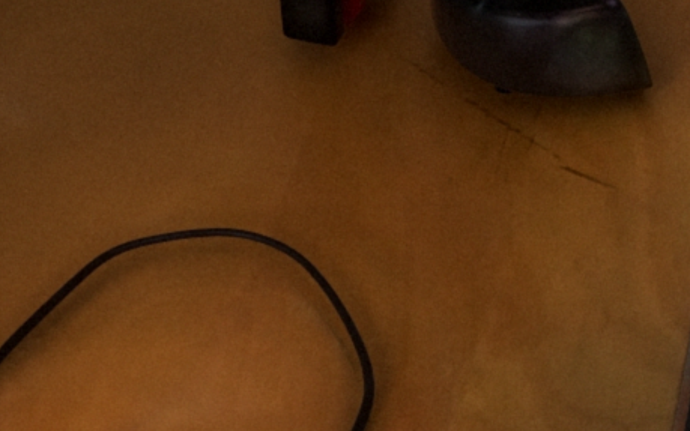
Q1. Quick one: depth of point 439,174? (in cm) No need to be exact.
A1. 110

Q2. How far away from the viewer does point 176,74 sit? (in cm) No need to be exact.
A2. 116

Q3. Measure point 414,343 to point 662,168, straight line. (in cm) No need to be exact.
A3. 12

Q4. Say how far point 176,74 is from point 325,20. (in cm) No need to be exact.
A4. 6

